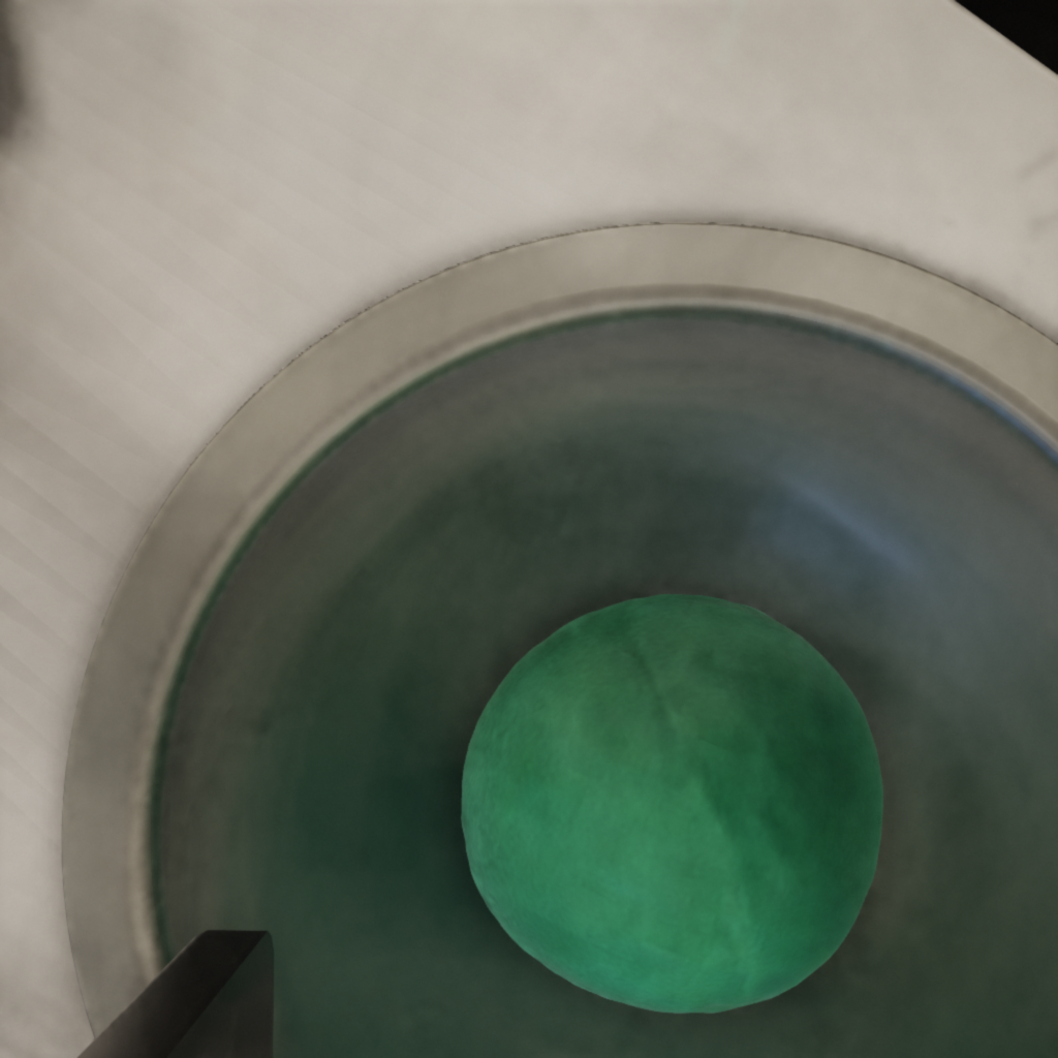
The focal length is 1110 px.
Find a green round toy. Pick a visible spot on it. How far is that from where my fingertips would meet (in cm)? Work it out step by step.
Where the fingertips would meet: at (656, 994), depth ~ 11.7 cm
Green round toy: at (602, 779), depth ~ 14.7 cm
Forward = object depth - fingertip depth = 14.7 - 11.7 = 3.0 cm
Right of the fingertips ~ -0.4 cm
Down from the fingertips ~ -1.6 cm
Distance = sqrt(forward**2 + right**2 + down**2) = sqrt(3.0**2 + (-0.4)**2 + (-1.6)**2) = 3.4 cm
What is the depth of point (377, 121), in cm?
14.8
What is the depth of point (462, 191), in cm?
14.8
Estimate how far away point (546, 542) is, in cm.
20.0
